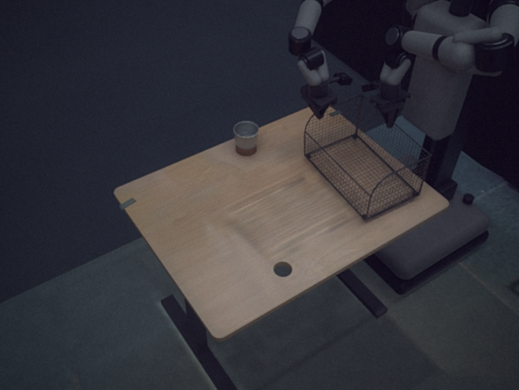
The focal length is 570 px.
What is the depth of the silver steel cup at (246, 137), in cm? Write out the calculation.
Physical size ≈ 11.1 cm
Edge pixels: (246, 121), (246, 156)
Apparent size = 156 - 121 = 35 px
Distance = focal length × physical size / apparent size = 570 × 11.1 / 35 = 180.8 cm
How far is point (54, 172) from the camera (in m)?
2.572
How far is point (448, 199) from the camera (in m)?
2.206
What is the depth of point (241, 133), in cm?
181.0
